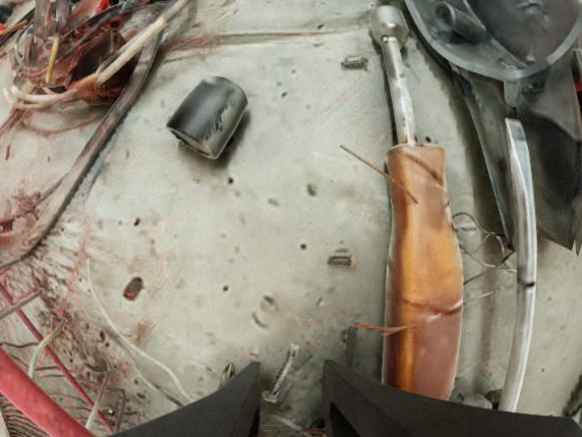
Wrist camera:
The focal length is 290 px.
In this image, the depth of the orange handled nut driver at 434,268 is roughly 8.0cm.
In this image, the depth of the red wire fan guard at 11,377 is roughly 2.6cm.
In this image, the depth of the small dark cylinder at 210,133 is roughly 8.9cm.
